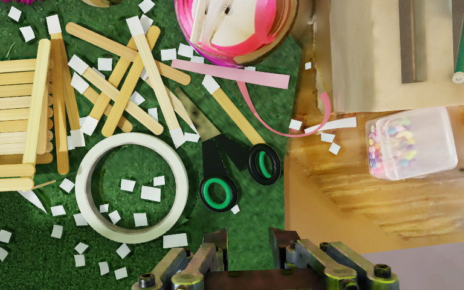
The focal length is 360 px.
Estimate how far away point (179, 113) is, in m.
0.313
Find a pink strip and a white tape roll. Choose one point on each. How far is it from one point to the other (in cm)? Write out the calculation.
Pink strip: at (236, 74), depth ≈ 30.9 cm
White tape roll: at (80, 184), depth ≈ 30.6 cm
Gap in the image plane ≈ 16.5 cm
Depth gap = 30.9 - 30.6 = 0.3 cm
Total distance = sqrt(gap in the image plane^2 + depth gap^2) = sqrt(16.5^2 + 0.3^2) = 16.5 cm
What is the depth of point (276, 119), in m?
0.315
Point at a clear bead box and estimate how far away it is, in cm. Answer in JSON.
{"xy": [414, 138], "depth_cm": 29.7}
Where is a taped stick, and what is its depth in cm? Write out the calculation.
Position in the image: (142, 49)
Opposite edges: (131, 17), (180, 144)
Size in pixels = sqrt((180 - 131)^2 + (144 - 17)^2) = 136 px
True size ≈ 11.5 cm
Depth = focal length * true size / size in pixels = 360 * 11.5 / 136 = 30.4 cm
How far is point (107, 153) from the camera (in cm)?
31.5
